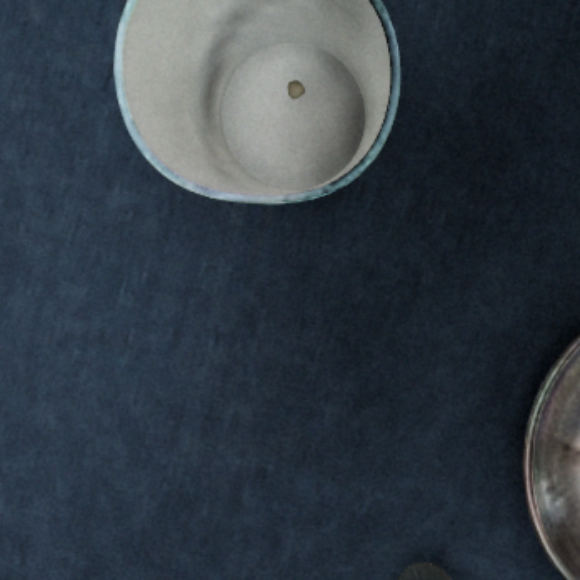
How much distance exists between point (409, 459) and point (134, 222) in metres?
0.139

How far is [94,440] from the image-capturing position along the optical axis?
32.3 cm

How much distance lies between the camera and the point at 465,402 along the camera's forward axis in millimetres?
304

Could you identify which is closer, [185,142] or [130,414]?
[185,142]

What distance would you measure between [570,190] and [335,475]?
5.59 inches

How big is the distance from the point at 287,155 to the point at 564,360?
0.416 ft

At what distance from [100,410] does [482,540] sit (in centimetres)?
15.9

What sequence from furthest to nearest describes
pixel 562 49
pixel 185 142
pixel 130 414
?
pixel 130 414
pixel 562 49
pixel 185 142

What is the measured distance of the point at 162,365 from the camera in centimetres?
31.8

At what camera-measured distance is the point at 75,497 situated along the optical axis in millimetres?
326

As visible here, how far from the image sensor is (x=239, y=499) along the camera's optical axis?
0.317 metres

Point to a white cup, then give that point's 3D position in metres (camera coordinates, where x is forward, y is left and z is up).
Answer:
(319, 17), at (0.262, -0.010, 0.087)

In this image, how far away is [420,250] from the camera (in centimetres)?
30.2

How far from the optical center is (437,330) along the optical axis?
30.3 cm

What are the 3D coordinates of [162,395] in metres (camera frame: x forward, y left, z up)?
(0.319, 0.049, -0.042)

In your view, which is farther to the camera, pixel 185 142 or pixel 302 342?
pixel 302 342

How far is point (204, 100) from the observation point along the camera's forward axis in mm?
285

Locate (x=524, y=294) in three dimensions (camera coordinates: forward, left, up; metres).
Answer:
(0.298, -0.089, -0.002)
